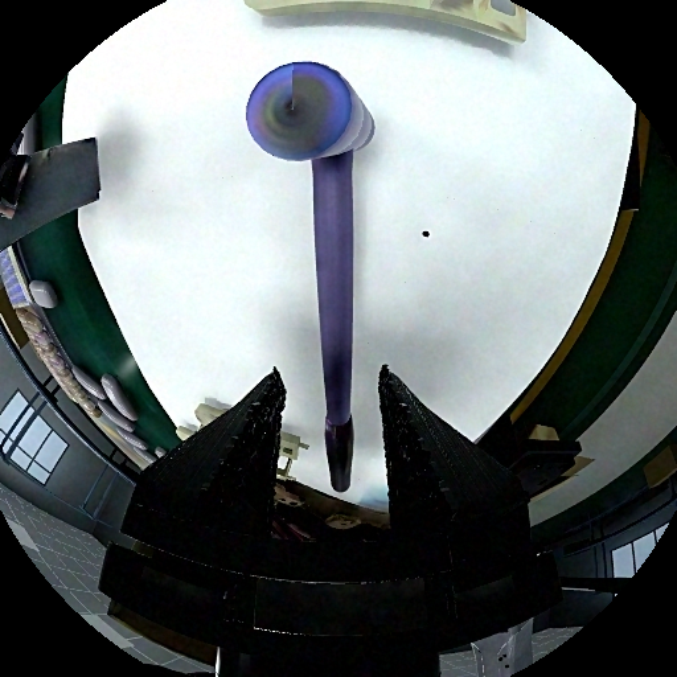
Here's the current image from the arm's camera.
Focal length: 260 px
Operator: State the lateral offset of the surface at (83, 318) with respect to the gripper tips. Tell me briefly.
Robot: Looks like 0.300 meters to the left.
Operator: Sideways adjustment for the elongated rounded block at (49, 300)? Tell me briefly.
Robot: 0.364 meters to the left to line up with the elongated rounded block at (49, 300).
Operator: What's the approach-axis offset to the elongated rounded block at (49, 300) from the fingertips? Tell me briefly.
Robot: 0.091 meters ahead.
